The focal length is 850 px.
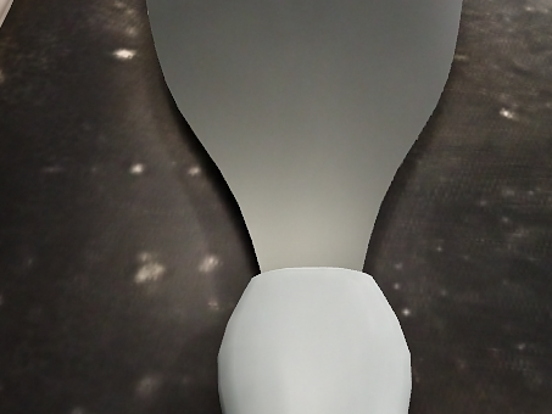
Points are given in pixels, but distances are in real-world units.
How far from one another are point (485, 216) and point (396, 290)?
34 mm

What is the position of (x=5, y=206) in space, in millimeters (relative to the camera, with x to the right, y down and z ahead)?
(-72, 0, 230)

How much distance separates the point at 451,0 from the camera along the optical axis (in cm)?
27.9

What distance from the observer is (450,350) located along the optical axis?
19.7cm

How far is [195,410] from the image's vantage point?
18.9 centimetres

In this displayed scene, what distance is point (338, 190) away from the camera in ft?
0.725

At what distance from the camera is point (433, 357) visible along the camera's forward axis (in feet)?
0.643

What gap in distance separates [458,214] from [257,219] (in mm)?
53

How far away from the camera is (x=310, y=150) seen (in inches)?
9.13

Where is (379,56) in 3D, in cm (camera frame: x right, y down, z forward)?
(3.1, -4.4, 26.0)

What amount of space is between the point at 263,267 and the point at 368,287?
0.027 m

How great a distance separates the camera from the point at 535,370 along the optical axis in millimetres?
193

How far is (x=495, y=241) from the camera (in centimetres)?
21.8

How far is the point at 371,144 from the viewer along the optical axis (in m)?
0.233

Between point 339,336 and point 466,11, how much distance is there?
142mm

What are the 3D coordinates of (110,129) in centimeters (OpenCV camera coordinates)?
(-4.7, -2.1, 24.8)
